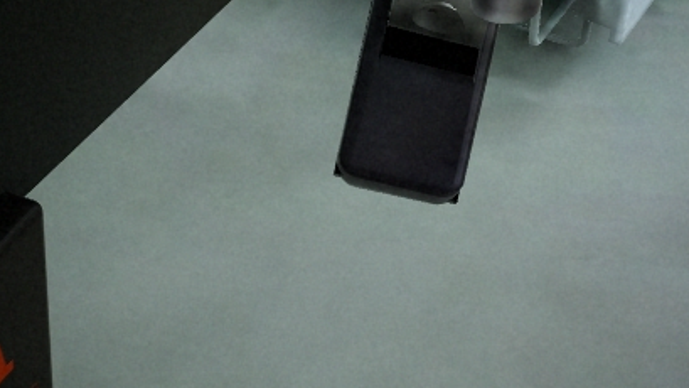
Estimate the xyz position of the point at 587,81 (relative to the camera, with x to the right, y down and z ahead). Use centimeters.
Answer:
(8.5, -3.9, 79.5)

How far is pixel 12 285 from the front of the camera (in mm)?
219

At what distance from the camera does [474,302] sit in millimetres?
705

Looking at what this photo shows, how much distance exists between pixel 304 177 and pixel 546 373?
0.114m

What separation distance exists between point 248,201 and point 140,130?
1.99 inches

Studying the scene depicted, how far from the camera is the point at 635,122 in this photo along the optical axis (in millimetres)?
779

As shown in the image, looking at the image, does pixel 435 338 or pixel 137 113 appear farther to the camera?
pixel 137 113

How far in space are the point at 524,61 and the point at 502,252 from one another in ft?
0.337

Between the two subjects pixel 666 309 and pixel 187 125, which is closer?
pixel 666 309

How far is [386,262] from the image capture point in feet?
2.352

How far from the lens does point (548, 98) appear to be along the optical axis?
2.579ft

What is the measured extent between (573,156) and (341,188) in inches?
3.19

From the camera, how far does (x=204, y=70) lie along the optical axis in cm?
78.8

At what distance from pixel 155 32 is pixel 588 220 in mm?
510

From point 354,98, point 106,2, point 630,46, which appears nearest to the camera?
point 106,2

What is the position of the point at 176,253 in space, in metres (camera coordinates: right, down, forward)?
(-0.053, 0.019, 0.715)

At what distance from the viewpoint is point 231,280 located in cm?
70.6

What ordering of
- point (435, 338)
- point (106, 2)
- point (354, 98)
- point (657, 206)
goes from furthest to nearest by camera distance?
point (657, 206) > point (435, 338) > point (354, 98) > point (106, 2)

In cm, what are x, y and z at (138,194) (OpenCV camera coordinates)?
(-6.7, 0.0, 73.5)

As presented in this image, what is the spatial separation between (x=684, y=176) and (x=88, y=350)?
21.2 centimetres

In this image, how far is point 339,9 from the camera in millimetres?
820

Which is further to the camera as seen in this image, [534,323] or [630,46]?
[630,46]

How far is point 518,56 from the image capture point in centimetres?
80.4
